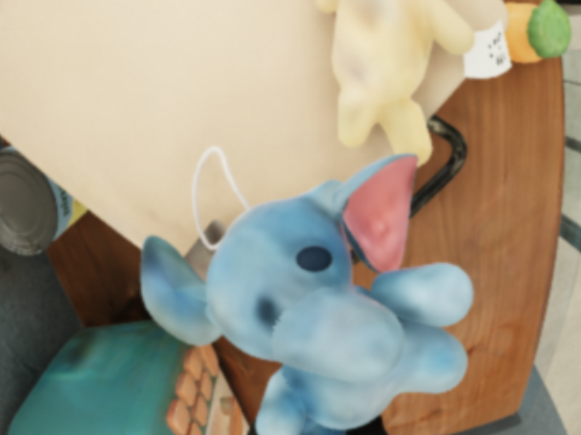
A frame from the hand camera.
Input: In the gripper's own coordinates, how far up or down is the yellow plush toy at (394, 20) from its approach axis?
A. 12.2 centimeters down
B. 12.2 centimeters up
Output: B
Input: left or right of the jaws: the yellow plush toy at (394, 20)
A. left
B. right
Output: B
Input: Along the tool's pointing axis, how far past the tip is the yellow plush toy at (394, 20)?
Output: 0.7 centimeters
